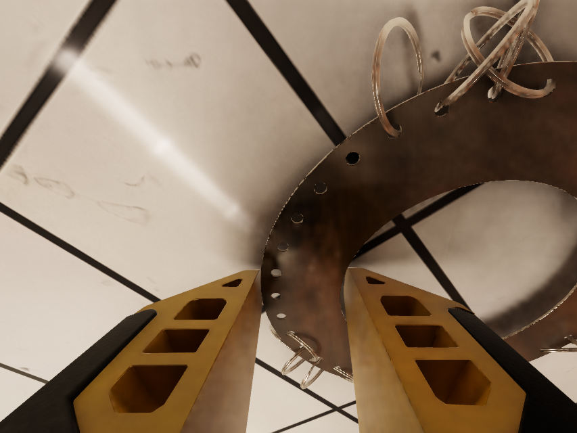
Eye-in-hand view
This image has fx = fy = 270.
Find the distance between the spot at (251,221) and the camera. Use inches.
4 inches
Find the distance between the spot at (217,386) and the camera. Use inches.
2 inches
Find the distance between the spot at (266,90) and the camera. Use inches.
3 inches
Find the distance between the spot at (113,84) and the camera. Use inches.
3 inches
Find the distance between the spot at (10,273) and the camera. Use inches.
4 inches
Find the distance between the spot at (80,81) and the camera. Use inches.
3 inches
